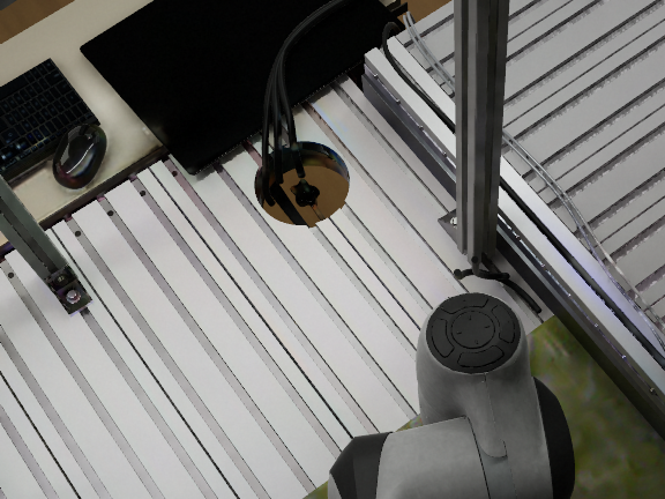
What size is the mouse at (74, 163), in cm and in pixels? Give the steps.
Physical size ≈ 7.7 cm
Edge pixels: (63, 187), (94, 124)
Apparent size = √((94 - 63)² + (187 - 124)²) = 70 px
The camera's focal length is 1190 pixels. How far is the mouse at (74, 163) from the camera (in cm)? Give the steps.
Distance = focal length · physical size / apparent size = 1190 · 7.7 / 70 = 130.9 cm
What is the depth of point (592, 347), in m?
1.17
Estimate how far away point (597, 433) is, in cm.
115.6
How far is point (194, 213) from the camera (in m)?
1.26
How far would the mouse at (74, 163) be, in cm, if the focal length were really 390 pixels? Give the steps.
Distance = focal length · physical size / apparent size = 390 · 7.7 / 70 = 42.9 cm
